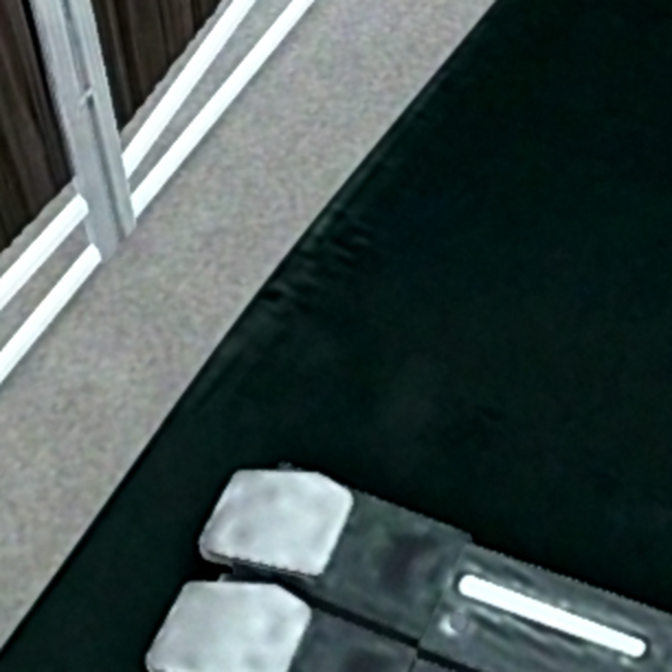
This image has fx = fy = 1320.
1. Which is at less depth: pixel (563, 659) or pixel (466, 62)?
pixel (563, 659)
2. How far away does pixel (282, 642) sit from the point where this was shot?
31.8 centimetres
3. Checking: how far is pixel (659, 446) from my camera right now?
36.0 centimetres
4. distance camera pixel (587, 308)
38.1 centimetres
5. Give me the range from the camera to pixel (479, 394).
36.8 centimetres
